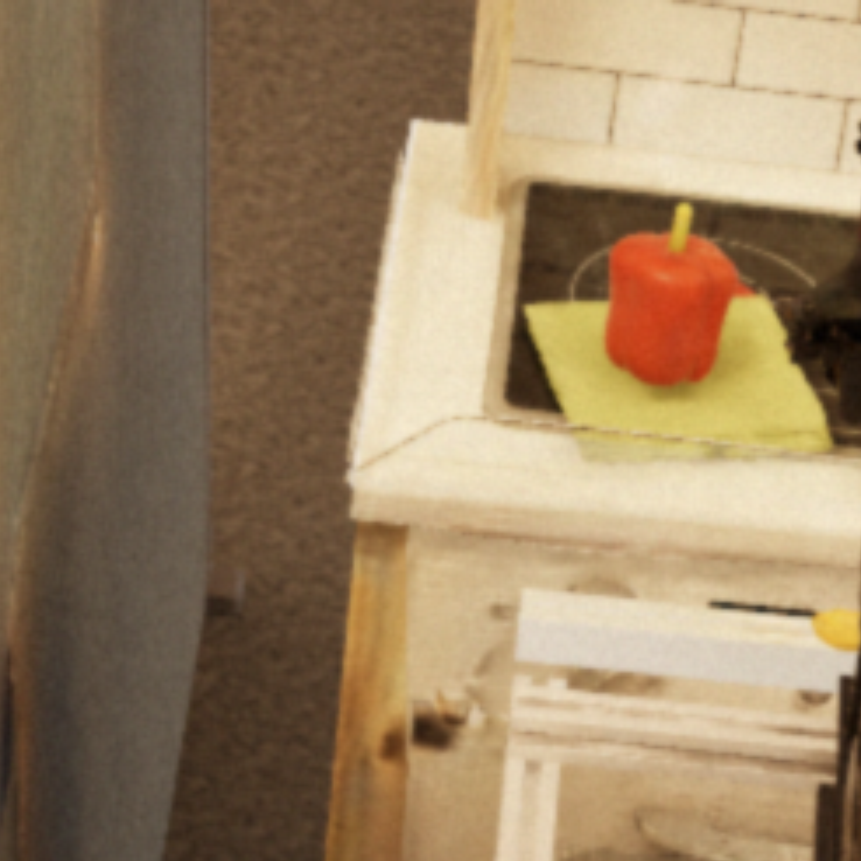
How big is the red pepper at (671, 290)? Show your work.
Physical size ≈ 7.4 cm
Edges: (663, 387), (679, 203)
Size in pixels = √((679 - 663)² + (387 - 203)²) = 185 px
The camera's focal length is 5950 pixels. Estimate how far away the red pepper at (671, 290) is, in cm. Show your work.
Depth = focal length × physical size / size in pixels = 5950 × 7.4 / 185 = 238.0 cm
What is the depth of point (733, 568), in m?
2.362
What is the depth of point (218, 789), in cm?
329.3
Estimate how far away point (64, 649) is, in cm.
267.0
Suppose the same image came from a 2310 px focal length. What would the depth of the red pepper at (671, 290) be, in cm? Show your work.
Depth = focal length × physical size / size in pixels = 2310 × 7.4 / 185 = 92.4 cm
